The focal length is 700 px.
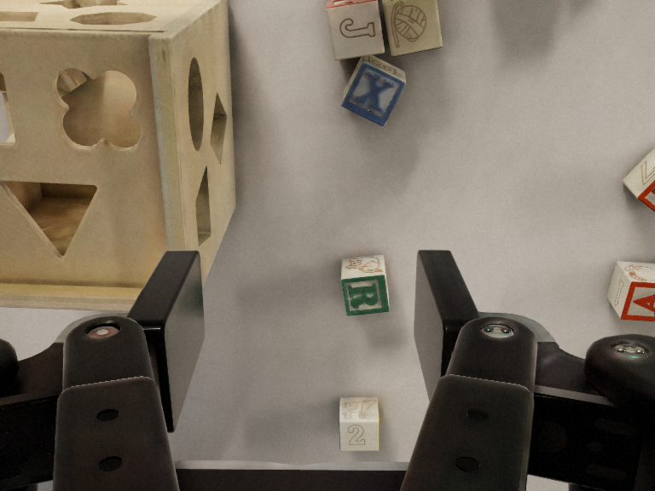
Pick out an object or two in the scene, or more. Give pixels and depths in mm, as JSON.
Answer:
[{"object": "lone letter block", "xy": [362, 285], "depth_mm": 479}]

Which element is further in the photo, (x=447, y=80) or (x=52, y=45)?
(x=447, y=80)

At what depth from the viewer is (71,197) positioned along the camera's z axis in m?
0.476

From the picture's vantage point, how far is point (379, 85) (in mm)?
417

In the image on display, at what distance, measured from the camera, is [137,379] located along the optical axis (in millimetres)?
88

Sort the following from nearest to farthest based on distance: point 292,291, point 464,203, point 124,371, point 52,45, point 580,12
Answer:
point 124,371 → point 52,45 → point 580,12 → point 464,203 → point 292,291

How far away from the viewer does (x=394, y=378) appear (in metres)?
0.549

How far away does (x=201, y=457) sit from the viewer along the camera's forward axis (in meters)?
0.595

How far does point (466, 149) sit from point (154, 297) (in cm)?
36.6

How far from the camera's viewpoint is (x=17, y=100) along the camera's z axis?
328 mm

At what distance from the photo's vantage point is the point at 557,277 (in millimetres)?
503

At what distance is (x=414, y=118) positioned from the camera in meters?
0.456

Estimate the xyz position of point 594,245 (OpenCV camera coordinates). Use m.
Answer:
(0.186, 0.000, 0.490)

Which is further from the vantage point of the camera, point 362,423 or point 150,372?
point 362,423

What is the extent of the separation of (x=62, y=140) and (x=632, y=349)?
0.296 meters

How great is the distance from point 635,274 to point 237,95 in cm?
29.3

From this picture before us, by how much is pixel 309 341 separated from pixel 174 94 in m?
0.271

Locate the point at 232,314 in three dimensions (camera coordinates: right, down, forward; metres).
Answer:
(-0.072, 0.052, 0.529)
